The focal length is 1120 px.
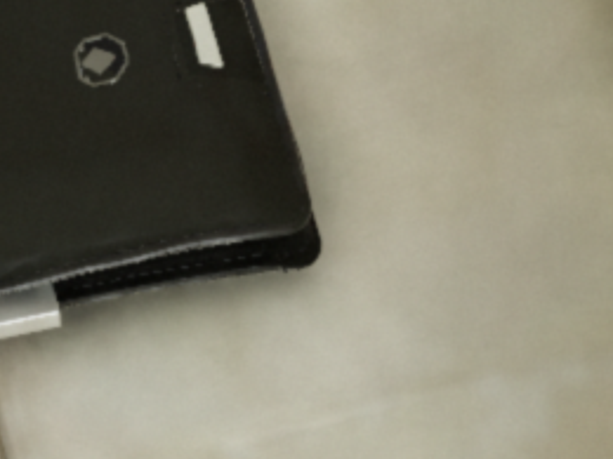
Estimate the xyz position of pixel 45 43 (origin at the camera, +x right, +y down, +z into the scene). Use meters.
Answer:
(-0.051, -0.036, 0.212)

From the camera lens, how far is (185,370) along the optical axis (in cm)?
22.2

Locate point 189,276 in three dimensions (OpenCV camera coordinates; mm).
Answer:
(-23, 9, 221)

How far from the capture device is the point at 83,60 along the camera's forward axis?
0.212 metres

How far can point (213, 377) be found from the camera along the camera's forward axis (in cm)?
22.3

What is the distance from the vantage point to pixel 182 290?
0.229 meters

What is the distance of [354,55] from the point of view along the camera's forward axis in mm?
256

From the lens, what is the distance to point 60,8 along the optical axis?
0.706 feet

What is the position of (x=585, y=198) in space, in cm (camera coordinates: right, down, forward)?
(6.3, -0.7, 26.1)

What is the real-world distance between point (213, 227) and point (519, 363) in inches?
2.87

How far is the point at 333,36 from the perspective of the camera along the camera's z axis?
257mm

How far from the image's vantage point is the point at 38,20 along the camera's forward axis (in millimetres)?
213

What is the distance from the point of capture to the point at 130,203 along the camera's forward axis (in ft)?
0.683
